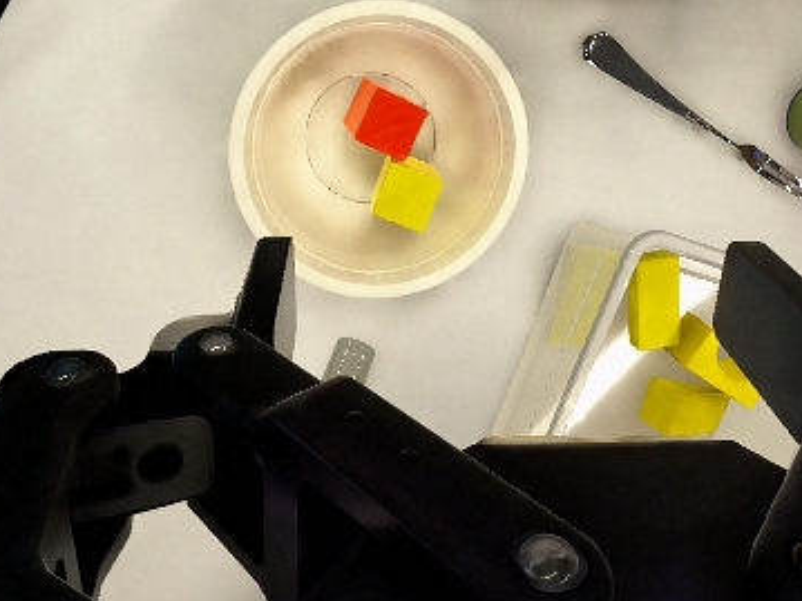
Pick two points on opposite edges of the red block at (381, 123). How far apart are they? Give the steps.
Actual size ~ 3.0 cm
Endpoints: (370, 147), (397, 92)
Size in pixels = sqrt((397 - 370)**2 + (147 - 92)**2) = 61 px
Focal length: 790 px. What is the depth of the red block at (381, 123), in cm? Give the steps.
Depth = focal length * actual size / size in pixels = 790 * 3.0 / 61 = 38.9 cm
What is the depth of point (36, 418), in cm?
9.4
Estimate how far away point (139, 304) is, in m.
0.461
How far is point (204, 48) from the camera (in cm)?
43.6
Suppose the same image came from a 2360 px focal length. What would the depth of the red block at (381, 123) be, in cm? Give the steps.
Depth = focal length * actual size / size in pixels = 2360 * 3.0 / 61 = 116.1 cm
